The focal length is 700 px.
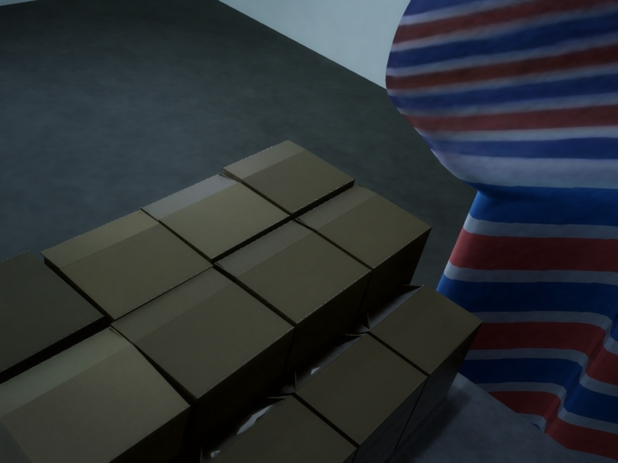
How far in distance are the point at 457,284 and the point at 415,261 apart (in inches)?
16.37

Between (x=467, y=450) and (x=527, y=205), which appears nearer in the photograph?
(x=467, y=450)

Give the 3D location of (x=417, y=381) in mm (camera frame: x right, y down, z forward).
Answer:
(160, 222, 1033)

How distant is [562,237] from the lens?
1562 millimetres

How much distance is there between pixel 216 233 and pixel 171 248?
8.0cm

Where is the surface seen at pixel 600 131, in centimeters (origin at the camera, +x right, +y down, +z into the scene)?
(59.4, -20.5, 142.7)

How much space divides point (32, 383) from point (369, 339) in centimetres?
50.3

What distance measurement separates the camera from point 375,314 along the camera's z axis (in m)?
1.18

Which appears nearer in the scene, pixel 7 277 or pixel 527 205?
pixel 7 277

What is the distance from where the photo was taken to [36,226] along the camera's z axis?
2.53m

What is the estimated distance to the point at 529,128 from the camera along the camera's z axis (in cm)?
136.9

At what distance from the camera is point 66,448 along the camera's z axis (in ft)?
2.38

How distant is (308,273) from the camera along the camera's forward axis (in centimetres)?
102.7

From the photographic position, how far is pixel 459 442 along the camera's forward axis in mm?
1207

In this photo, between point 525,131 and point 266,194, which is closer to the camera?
point 266,194

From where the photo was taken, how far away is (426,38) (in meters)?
1.17

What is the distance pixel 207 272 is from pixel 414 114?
0.52 m

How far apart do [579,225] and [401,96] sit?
22.82 inches

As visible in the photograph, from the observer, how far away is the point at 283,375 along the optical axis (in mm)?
1004

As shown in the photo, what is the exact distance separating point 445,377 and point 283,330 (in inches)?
14.68

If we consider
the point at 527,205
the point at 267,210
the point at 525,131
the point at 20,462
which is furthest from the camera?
the point at 527,205

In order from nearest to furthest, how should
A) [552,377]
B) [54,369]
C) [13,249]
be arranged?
[54,369]
[552,377]
[13,249]

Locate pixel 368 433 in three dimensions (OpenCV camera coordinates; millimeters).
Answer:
(80, 272, 941)
